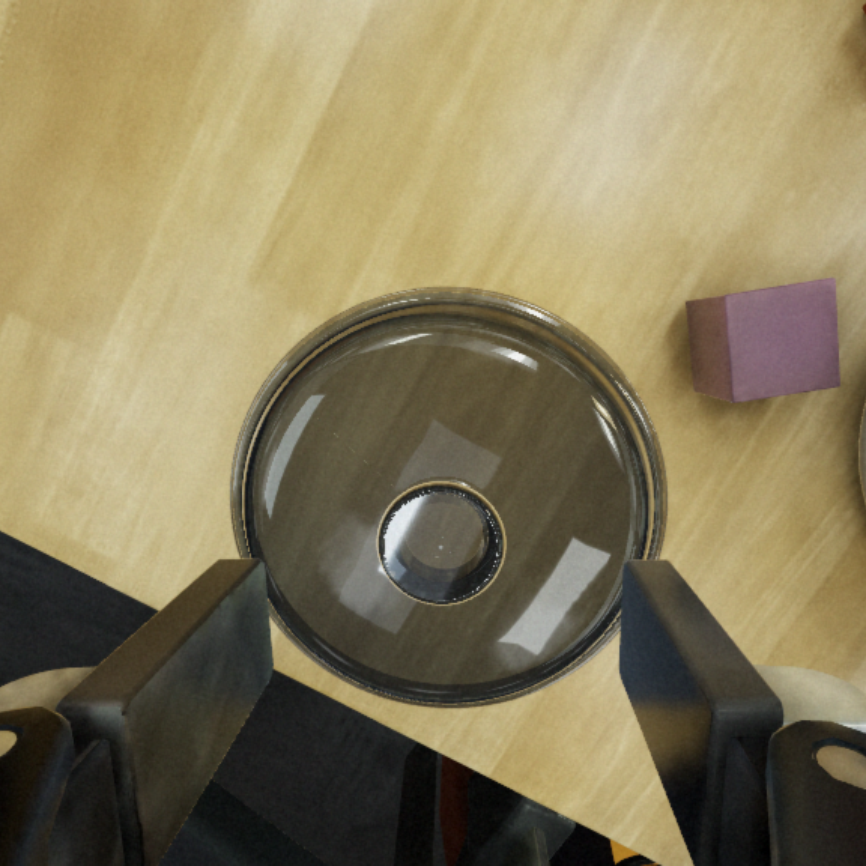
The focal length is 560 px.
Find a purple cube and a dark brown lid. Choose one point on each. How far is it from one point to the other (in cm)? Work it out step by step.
Purple cube: pixel (794, 348), depth ≈ 12.9 cm
Dark brown lid: pixel (492, 454), depth ≈ 14.1 cm
Offset across the image ≈ 7.4 cm
Depth offset = 14.1 - 12.9 = 1.2 cm
Straight-line distance = √(offset across the image² + depth offset²) = √(7.4² + 1.2²) = 7.5 cm
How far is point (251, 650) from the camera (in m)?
0.085
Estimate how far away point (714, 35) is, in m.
0.142
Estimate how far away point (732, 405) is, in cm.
15.8
